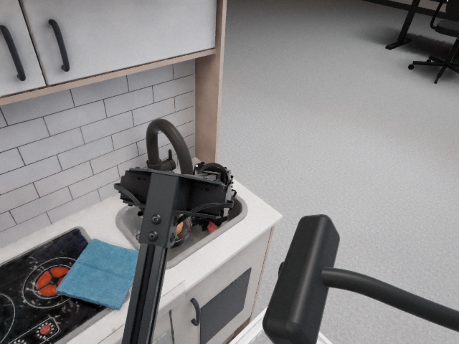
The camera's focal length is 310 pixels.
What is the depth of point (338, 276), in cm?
18.6
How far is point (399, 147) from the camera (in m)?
2.157
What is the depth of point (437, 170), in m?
1.985
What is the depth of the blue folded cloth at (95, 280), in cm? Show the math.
True size ~ 10.9 cm
Endpoints: (89, 302), (107, 243)
Size in the image = sqrt((107 - 89)**2 + (302 - 243)**2) = 62 px
Depth = focal length * true size / size in the image = 310 * 10.9 / 62 = 54.5 cm
